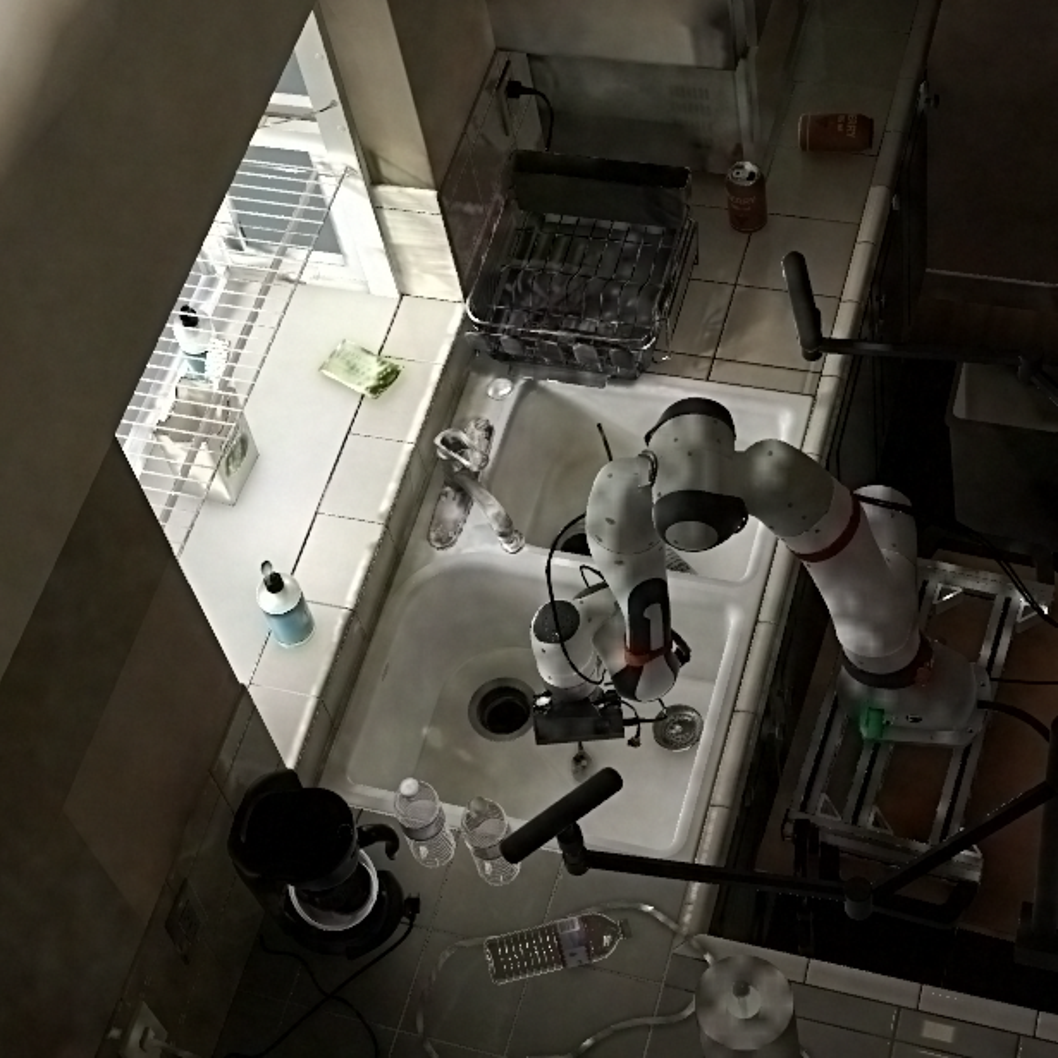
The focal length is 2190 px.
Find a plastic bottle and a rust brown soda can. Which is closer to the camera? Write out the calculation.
Plastic bottle: at (556, 940), depth ≈ 294.3 cm
Rust brown soda can: at (740, 195), depth ≈ 360.2 cm
Compare the depths: 294.3 < 360.2
Closer to the camera: plastic bottle
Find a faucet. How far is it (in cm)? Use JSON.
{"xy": [456, 498], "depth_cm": 346.2}
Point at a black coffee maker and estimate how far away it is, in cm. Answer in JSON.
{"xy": [274, 828], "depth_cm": 291.3}
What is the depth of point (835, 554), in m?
2.91
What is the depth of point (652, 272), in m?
3.65
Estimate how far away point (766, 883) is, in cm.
267.1
